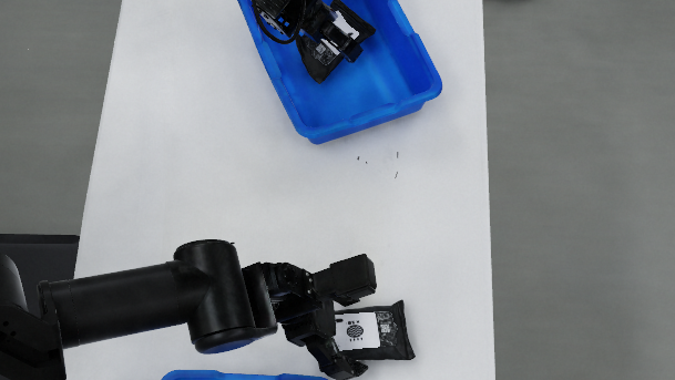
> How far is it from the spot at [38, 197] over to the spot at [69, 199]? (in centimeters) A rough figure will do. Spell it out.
seven centimetres
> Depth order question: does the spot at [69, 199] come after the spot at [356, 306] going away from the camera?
yep
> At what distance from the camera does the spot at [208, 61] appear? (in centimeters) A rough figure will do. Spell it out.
one hundred ninety centimetres
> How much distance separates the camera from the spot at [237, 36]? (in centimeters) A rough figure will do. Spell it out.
one hundred ninety-two centimetres
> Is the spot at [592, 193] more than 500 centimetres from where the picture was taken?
nope
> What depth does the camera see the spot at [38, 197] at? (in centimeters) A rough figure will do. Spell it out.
two hundred sixty-three centimetres
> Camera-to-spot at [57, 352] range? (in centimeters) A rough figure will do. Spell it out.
one hundred twenty-nine centimetres
